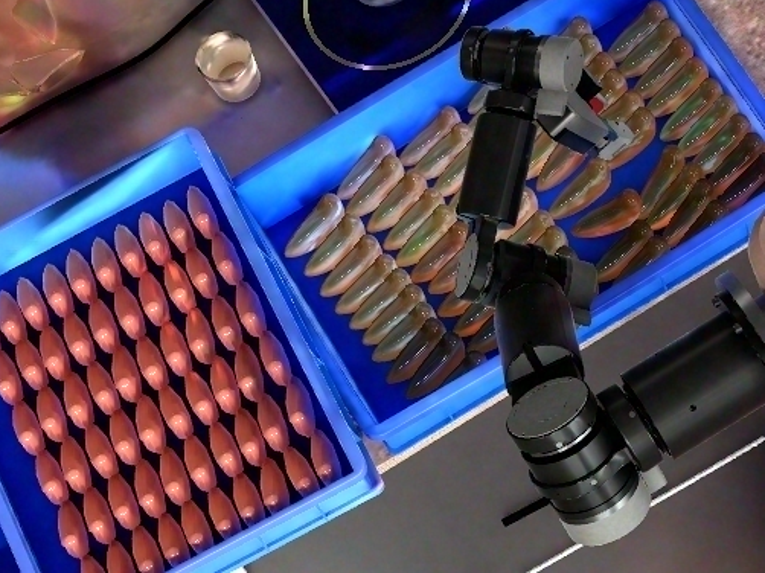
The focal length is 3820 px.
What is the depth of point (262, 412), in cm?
438.5
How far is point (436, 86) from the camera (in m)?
4.610
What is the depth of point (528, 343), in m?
3.881
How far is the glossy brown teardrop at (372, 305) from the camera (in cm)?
478.7
